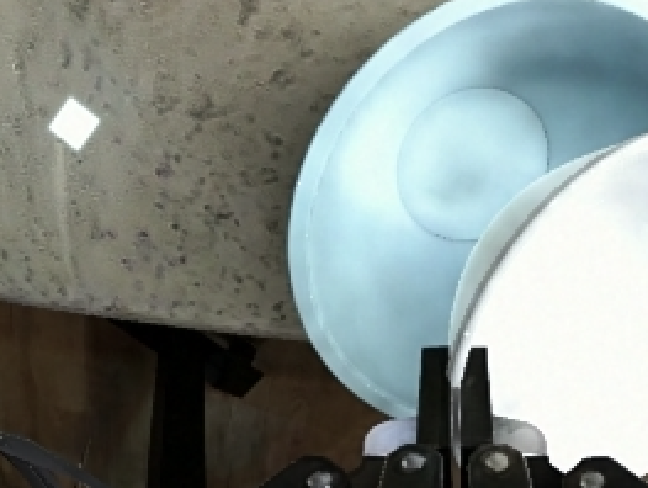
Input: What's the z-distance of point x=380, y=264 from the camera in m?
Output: 0.278
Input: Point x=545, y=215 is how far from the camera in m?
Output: 0.131
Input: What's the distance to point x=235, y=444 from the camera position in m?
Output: 1.463
